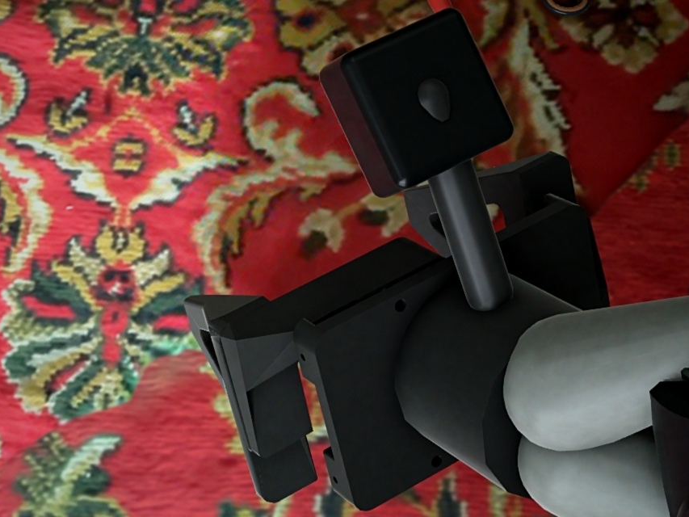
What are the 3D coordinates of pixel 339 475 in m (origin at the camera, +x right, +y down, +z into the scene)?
(-0.001, 0.066, 0.579)

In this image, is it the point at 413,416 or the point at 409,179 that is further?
the point at 413,416

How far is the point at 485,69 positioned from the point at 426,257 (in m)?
0.065

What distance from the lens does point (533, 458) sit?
1.766 feet

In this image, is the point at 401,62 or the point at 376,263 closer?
the point at 401,62

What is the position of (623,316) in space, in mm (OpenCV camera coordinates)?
(76, 16, 517)

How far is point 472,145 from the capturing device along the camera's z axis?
0.538 m

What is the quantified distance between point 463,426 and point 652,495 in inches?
2.25

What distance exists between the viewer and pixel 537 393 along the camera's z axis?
52.3cm

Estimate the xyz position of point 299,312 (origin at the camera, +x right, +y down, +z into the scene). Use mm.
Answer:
(-14, 16, 570)

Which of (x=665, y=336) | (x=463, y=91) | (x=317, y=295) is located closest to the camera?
(x=665, y=336)

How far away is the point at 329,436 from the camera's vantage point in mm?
572

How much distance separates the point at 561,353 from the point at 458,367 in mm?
38

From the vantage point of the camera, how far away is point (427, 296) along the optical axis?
0.570 m

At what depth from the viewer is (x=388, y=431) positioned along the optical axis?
0.578 m

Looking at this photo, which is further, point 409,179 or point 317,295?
point 317,295

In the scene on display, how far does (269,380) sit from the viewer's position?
1.889 ft

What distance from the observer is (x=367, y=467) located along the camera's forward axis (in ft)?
1.895

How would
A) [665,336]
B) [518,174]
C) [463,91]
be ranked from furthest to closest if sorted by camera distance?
1. [518,174]
2. [463,91]
3. [665,336]

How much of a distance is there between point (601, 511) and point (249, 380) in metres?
0.111

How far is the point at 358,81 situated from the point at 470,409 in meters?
0.098

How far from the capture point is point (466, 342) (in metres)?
0.549
